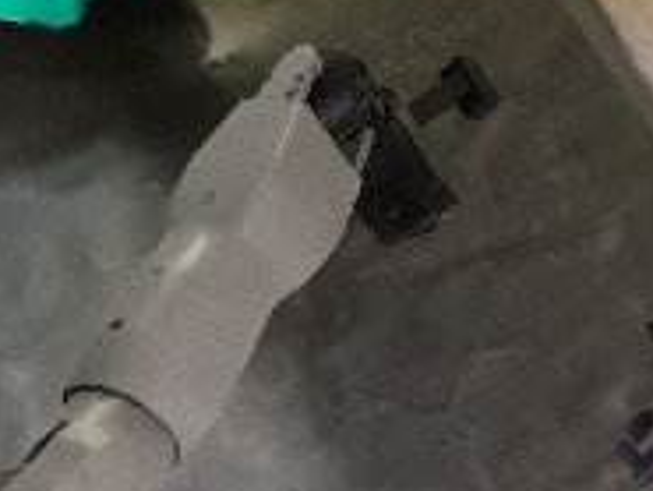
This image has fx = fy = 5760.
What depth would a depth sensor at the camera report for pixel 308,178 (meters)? 4.15 meters
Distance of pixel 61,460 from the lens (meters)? 3.99 meters
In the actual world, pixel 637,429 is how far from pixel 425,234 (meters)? 0.22 meters
